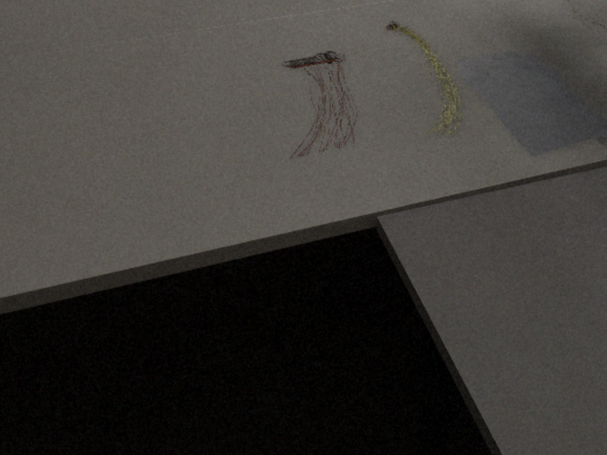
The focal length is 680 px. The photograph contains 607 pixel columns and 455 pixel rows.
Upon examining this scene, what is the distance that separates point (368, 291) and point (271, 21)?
0.773m

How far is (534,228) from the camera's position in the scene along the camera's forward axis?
0.828m

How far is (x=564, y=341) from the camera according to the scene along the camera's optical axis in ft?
2.260

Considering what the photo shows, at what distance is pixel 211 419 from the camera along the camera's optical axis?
154.1 centimetres

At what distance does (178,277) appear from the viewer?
6.235ft

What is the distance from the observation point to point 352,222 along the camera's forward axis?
2.839 feet

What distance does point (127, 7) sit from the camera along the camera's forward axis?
1403 millimetres

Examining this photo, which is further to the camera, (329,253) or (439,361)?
(329,253)

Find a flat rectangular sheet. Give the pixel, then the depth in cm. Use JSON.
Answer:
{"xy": [514, 86], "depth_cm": 107.5}

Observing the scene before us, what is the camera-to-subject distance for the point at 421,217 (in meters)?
0.860

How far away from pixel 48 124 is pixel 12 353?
873 millimetres

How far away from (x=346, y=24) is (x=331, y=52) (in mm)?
114

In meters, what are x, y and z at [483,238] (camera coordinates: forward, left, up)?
(0.821, -0.222, -0.014)

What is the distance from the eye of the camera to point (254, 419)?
5.016ft

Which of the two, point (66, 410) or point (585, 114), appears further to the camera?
point (66, 410)

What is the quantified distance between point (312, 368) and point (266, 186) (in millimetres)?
803

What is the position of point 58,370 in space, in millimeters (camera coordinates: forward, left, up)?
(1690, 580, -345)
